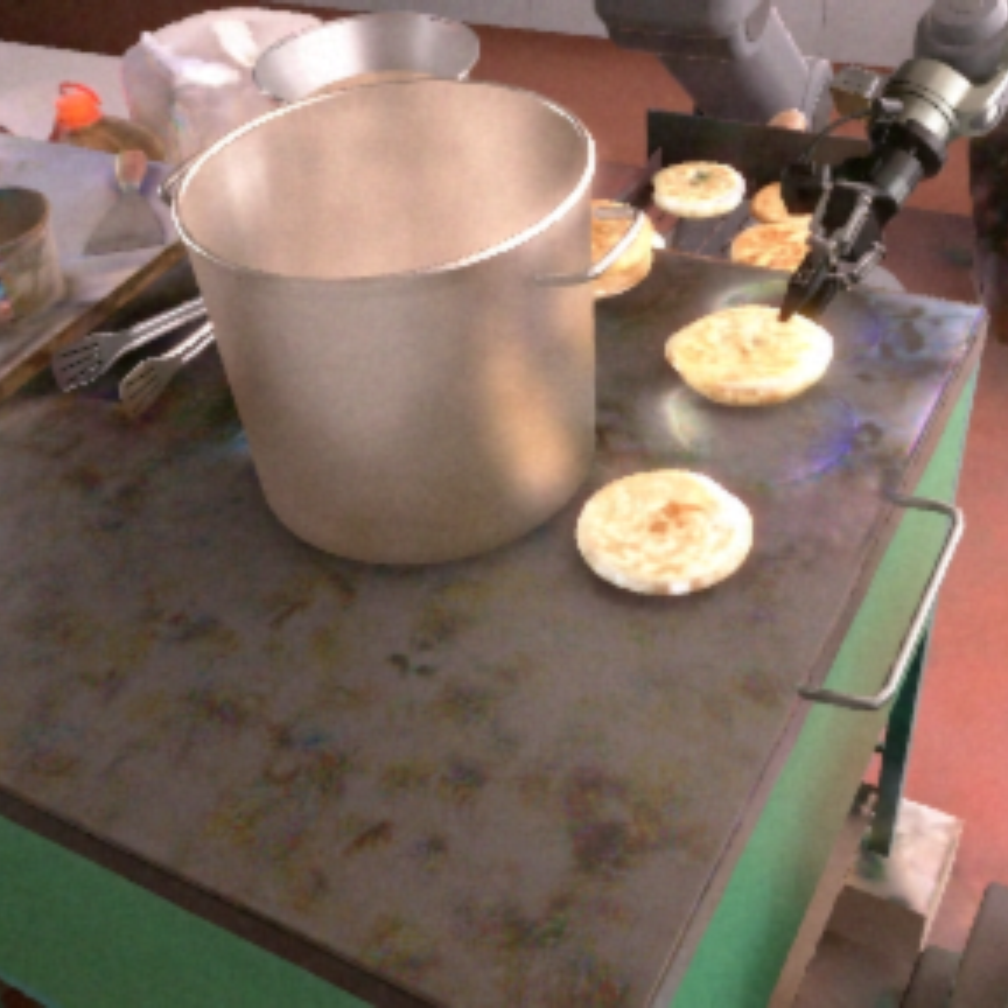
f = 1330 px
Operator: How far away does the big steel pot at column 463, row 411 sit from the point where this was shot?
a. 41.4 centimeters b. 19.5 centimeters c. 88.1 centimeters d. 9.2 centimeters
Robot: c
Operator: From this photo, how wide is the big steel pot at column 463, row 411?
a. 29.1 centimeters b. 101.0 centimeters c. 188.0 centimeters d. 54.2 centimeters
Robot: a
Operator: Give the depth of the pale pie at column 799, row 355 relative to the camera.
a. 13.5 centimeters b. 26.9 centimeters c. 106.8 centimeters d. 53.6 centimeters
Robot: c
